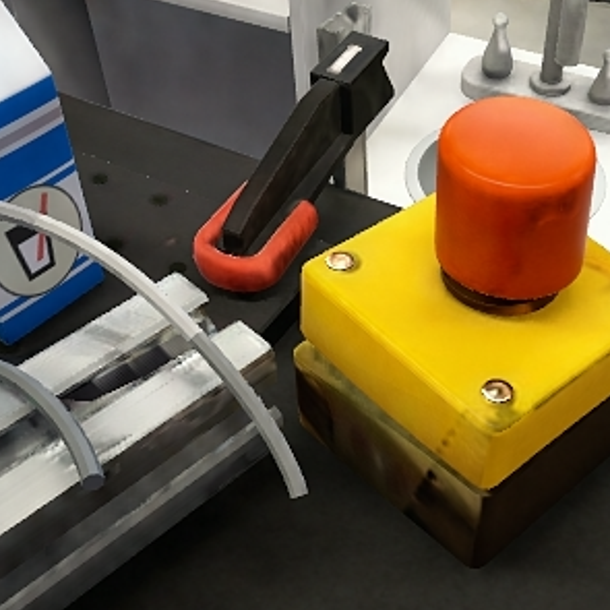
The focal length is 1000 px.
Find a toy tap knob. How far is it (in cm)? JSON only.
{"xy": [495, 50], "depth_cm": 86.5}
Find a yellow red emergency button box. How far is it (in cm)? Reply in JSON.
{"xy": [445, 383], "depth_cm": 23.6}
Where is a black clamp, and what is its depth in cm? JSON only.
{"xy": [338, 102], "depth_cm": 34.5}
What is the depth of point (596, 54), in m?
1.790
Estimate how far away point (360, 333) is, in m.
0.250
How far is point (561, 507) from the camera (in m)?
0.288
